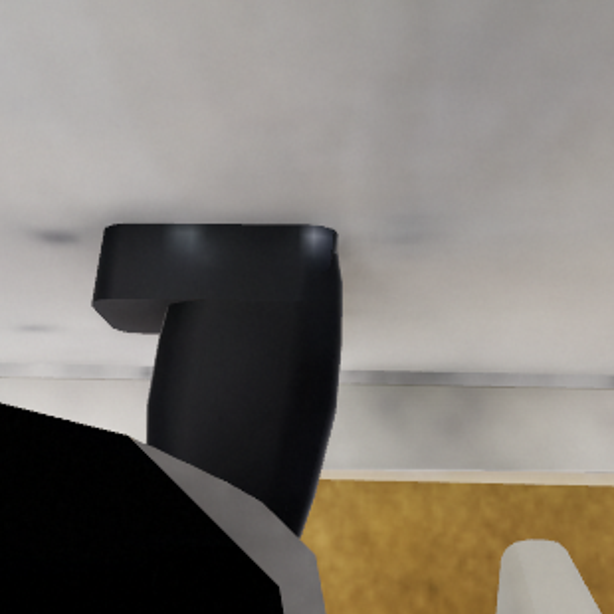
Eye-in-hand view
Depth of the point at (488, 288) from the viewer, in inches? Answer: around 6.3 in
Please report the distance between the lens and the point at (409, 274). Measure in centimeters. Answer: around 15.4 cm
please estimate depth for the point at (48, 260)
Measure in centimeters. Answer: around 14.9 cm
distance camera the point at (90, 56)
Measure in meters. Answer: around 0.086 m
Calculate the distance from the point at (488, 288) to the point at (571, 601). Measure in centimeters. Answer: around 8.6 cm
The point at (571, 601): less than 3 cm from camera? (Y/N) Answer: N
